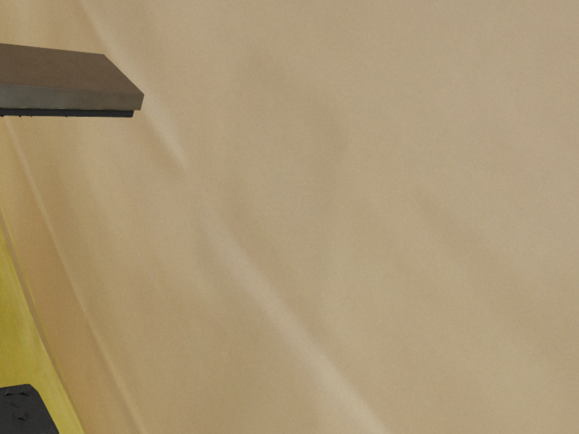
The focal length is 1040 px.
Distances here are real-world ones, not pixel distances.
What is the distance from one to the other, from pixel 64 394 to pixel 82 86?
0.52m

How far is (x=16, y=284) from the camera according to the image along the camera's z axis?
2.539 ft

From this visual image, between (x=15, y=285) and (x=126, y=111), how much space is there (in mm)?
562

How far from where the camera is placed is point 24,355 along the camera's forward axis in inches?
28.80

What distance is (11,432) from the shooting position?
279 millimetres

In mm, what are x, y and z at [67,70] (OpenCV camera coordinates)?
(-51, -33, 238)

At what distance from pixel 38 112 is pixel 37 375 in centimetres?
52.4

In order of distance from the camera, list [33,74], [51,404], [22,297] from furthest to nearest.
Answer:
[22,297] > [51,404] > [33,74]

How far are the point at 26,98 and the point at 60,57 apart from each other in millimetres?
24

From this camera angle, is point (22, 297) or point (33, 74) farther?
point (22, 297)

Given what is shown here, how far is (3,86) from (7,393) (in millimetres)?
107

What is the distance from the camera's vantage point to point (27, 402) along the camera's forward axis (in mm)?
291

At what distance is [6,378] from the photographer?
0.72 metres

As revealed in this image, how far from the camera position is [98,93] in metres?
0.23

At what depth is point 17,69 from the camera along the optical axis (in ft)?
0.75

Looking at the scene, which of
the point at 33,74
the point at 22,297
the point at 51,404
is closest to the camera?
the point at 33,74

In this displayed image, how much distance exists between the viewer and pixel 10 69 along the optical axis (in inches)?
8.95

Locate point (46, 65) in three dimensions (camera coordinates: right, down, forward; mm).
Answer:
(-55, -34, 236)

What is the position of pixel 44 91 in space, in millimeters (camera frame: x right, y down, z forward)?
(-53, -27, 226)

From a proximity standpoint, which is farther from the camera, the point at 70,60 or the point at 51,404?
the point at 51,404

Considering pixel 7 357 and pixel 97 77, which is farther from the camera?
pixel 7 357

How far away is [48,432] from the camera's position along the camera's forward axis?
0.28m
